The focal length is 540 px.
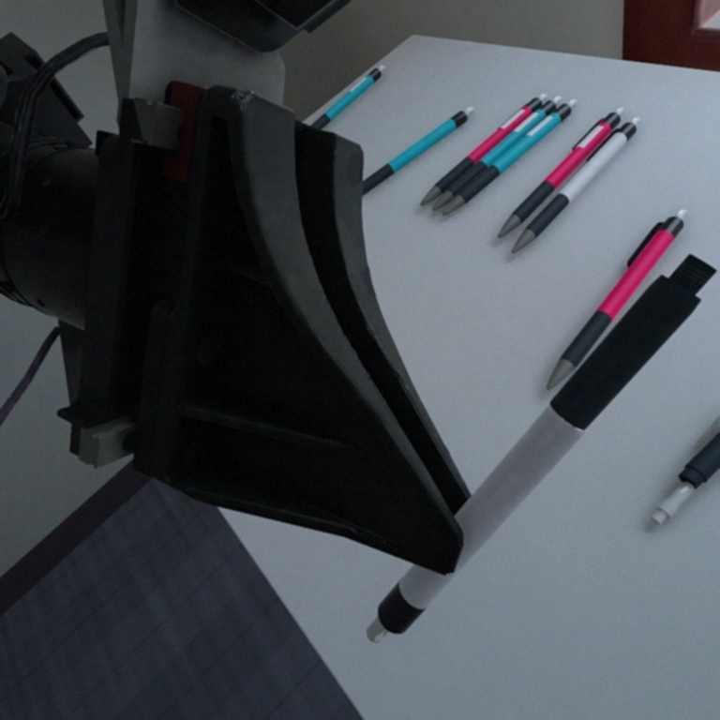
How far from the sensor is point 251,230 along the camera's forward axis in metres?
0.118

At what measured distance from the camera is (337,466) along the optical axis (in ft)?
0.458

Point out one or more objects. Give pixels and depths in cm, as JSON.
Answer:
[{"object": "white pen barrel", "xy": [533, 449], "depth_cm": 12.3}, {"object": "pink pen", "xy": [604, 314], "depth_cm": 28.5}]

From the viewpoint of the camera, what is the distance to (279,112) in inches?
4.82

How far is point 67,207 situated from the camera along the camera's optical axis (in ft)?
0.480

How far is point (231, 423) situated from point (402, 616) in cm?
7.1

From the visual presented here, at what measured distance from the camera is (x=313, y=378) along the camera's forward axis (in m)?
0.137

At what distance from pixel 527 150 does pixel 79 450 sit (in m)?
0.372

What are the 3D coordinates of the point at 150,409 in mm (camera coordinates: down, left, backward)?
(13, 54, -137)

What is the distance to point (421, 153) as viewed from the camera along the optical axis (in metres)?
0.444

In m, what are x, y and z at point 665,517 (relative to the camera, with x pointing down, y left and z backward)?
(0.066, -0.128, -0.224)

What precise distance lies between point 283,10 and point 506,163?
11.03 inches

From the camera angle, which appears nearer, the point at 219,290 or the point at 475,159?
the point at 219,290

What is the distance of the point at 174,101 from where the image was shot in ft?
0.395

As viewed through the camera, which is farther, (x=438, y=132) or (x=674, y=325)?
(x=438, y=132)

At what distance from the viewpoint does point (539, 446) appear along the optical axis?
0.402ft

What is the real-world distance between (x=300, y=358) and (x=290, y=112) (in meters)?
0.059

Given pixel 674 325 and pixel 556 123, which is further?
pixel 556 123
